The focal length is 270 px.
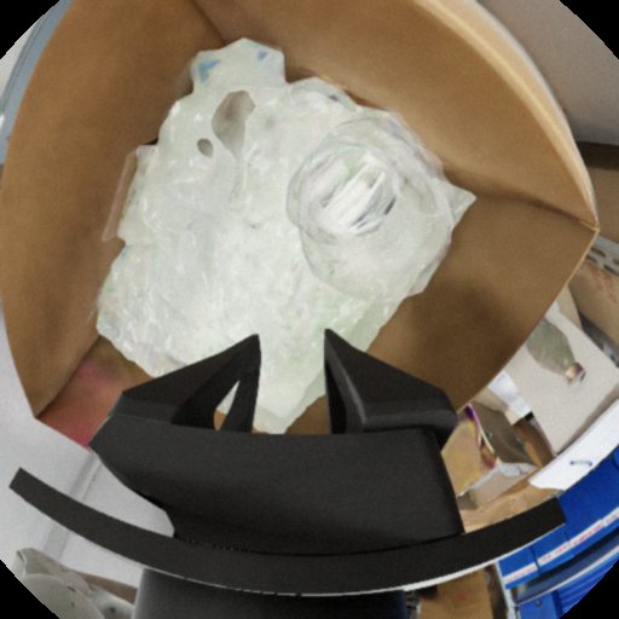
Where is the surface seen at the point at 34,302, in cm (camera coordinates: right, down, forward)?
(-29.9, -0.7, 19.0)

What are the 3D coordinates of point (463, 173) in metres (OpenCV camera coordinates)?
(0.196, -0.173, 0.281)

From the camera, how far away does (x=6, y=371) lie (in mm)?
595

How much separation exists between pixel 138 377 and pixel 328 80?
0.563 metres

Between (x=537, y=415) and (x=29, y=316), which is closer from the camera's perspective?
(x=29, y=316)

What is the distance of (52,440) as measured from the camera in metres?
0.614

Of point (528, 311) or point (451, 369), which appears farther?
point (451, 369)

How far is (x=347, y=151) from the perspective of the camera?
0.765 feet

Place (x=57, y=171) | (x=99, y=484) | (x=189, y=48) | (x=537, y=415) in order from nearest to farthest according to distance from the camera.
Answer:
1. (x=57, y=171)
2. (x=189, y=48)
3. (x=537, y=415)
4. (x=99, y=484)

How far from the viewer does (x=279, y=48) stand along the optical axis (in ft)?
0.725

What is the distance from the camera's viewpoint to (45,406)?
261mm

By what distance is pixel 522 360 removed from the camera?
0.354 metres

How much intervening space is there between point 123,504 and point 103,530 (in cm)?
113.8

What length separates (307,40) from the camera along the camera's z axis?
173 mm

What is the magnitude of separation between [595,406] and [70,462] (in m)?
1.393

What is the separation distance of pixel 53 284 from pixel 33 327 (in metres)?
0.056

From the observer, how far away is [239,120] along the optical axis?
28.0 cm
